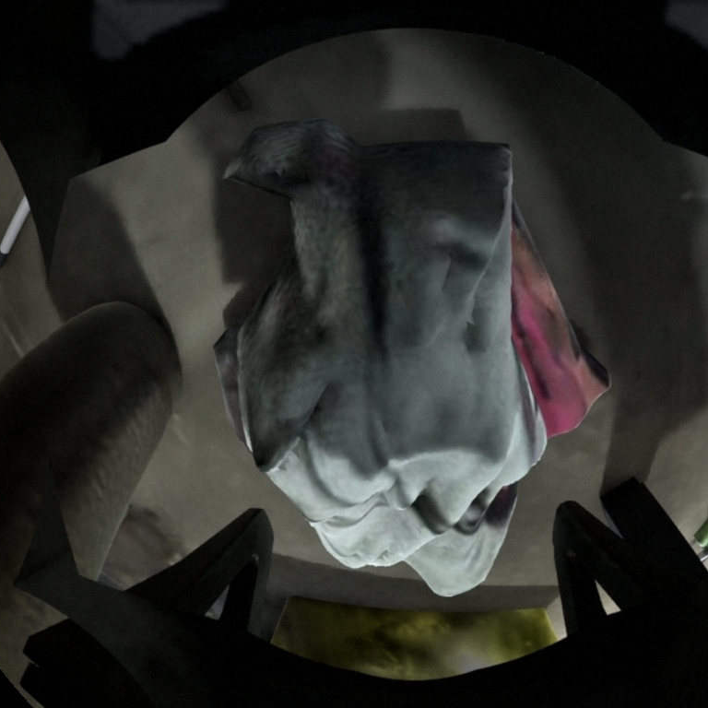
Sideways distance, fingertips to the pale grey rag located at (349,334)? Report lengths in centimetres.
left by 1.8
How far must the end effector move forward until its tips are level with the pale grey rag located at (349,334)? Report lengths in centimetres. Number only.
2.5
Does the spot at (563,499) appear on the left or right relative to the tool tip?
right
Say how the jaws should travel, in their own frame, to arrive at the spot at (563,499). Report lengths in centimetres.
right by 13.2, down by 13.7 and forward by 12.3
